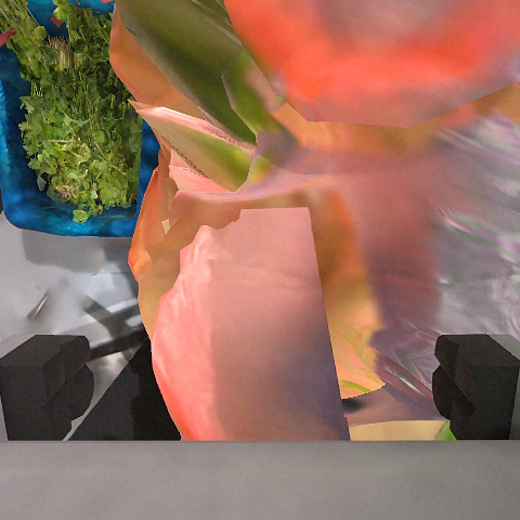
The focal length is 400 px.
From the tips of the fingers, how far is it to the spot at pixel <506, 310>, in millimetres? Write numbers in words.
one hundred six millimetres
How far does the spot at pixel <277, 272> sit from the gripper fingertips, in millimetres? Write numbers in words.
fifty-three millimetres
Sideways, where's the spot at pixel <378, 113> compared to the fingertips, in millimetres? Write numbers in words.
right thirty-five millimetres
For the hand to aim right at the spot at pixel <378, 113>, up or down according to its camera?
up
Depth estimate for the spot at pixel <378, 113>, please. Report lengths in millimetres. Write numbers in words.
one hundred twenty-nine millimetres
